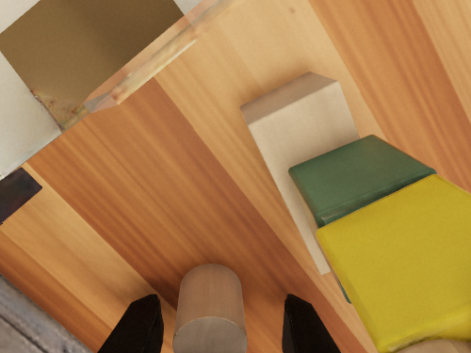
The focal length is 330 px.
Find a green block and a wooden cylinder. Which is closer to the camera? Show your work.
Green block: pixel (332, 192), depth ≈ 7.7 cm
Wooden cylinder: pixel (221, 318), depth ≈ 11.7 cm
Depths: 7.7 < 11.7
Closer: green block
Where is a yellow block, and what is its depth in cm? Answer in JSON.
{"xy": [415, 264], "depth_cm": 5.2}
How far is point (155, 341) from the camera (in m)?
0.122
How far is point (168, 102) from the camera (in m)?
0.121
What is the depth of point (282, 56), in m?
0.117
